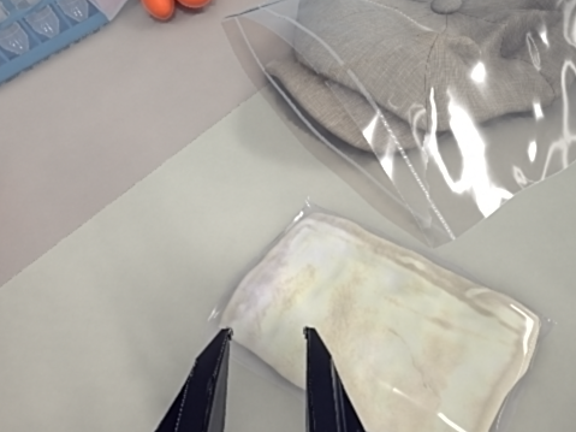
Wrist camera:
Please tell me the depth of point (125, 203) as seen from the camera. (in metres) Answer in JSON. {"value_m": 0.275}
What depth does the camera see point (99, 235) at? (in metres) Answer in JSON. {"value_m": 0.262}
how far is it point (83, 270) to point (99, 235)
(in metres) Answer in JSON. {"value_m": 0.028}
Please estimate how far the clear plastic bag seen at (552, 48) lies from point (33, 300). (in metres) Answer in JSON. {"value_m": 0.373}
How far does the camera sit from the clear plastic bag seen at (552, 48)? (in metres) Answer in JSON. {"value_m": 0.242}
